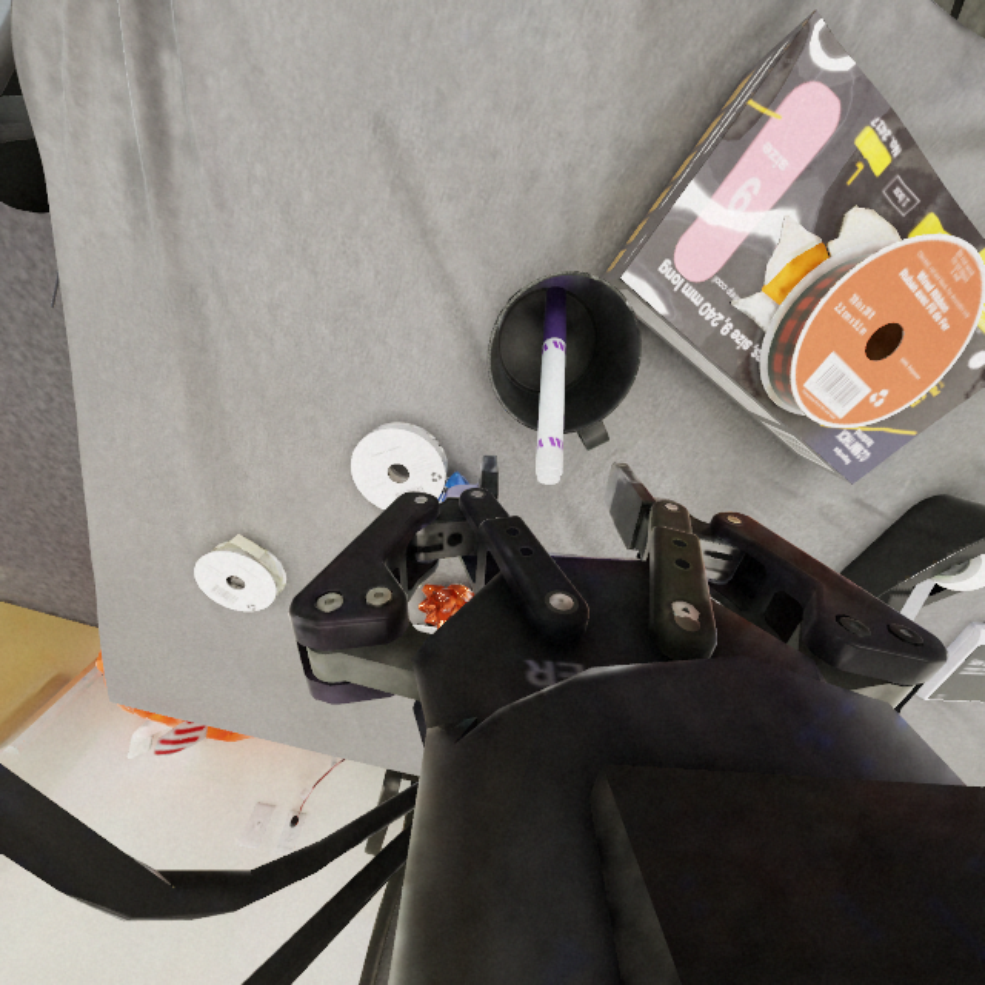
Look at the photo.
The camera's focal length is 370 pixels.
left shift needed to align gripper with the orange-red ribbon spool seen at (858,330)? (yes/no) no
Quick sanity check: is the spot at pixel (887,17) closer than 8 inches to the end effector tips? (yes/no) no
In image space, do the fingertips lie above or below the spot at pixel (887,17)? below
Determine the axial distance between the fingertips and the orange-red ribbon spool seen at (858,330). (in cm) 7 centimetres
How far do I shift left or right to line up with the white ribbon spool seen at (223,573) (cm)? 31 centimetres to the left
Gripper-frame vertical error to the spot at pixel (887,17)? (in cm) 22 centimetres up
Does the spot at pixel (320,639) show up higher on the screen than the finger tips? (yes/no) no
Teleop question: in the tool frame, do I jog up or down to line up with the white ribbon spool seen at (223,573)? down
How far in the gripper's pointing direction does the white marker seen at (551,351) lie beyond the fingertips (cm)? 8 centimetres
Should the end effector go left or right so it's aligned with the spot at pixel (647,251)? right
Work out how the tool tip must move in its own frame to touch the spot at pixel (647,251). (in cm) 6 centimetres to the right, 10 centimetres up, 10 centimetres forward
